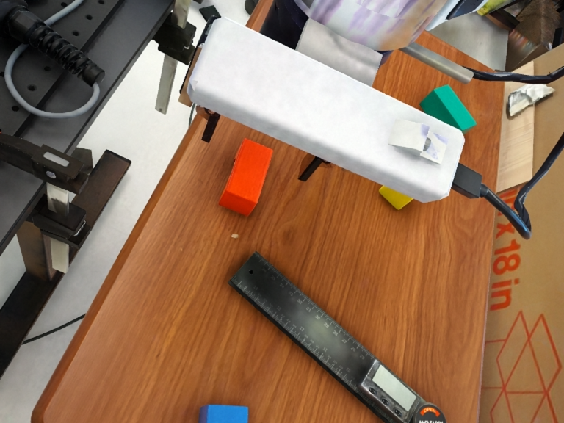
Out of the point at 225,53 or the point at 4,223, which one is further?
the point at 4,223

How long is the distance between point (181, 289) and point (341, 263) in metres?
0.15

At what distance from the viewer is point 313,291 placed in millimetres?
430

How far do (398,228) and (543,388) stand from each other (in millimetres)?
189

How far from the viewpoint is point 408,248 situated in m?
0.49

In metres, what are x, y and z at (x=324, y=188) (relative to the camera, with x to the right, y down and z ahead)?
(0.042, -0.023, 0.483)

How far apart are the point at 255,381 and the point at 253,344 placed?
1.13 inches

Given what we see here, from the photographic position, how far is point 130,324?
36.3 cm

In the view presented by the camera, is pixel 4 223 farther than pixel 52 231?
No

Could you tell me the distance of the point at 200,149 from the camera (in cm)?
45.0

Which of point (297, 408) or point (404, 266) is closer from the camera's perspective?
point (297, 408)

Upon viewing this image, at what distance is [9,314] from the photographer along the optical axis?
95.8cm

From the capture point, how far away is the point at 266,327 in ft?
1.31

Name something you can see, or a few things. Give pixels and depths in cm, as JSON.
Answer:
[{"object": "crumpled wad", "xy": [518, 95], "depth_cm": 64.7}, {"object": "angle ruler", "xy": [330, 352], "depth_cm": 39.9}, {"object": "dark grey handheld controller", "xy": [29, 29], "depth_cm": 40.9}, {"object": "orange arch block", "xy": [258, 157], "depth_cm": 43.3}]

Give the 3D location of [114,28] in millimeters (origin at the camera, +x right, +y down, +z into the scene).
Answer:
(-170, -186, 493)

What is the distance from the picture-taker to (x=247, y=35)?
8.47 inches

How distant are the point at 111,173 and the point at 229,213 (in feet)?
2.67

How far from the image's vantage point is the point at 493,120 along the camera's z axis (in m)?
0.63
